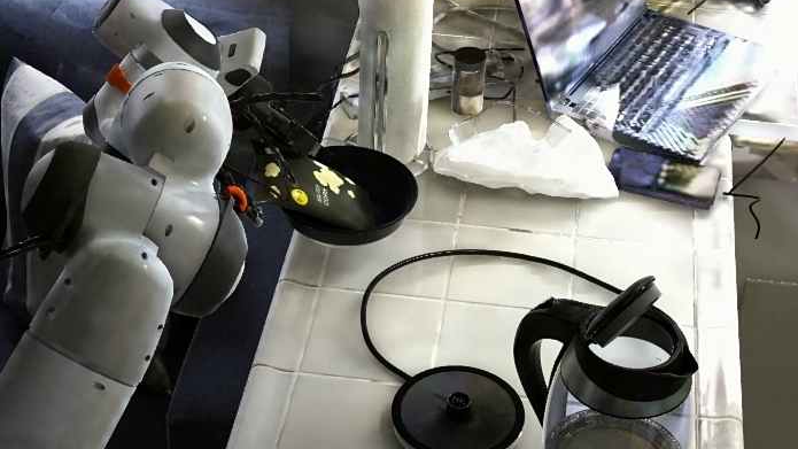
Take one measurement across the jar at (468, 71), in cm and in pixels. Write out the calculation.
Physical size ≈ 10.1 cm
Opposite edges: (466, 117), (470, 46)
Apparent size = √((470 − 466)² + (117 − 46)²) = 71 px
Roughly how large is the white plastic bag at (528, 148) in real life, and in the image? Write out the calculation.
Physical size ≈ 21.1 cm
Opposite edges: (450, 137), (603, 159)
Apparent size = √((603 − 450)² + (159 − 137)²) = 155 px
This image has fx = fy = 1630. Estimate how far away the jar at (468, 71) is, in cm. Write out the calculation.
Depth = focal length × physical size / apparent size = 1630 × 10.1 / 71 = 231.9 cm
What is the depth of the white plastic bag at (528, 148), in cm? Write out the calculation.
Depth = focal length × physical size / apparent size = 1630 × 21.1 / 155 = 221.9 cm
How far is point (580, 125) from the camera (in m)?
2.307
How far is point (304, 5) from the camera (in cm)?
300.5
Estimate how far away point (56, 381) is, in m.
1.394
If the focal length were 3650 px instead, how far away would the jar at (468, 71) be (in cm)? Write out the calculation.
Depth = focal length × physical size / apparent size = 3650 × 10.1 / 71 = 519.2 cm
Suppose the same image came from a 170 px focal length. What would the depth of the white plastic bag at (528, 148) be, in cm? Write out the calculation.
Depth = focal length × physical size / apparent size = 170 × 21.1 / 155 = 23.1 cm
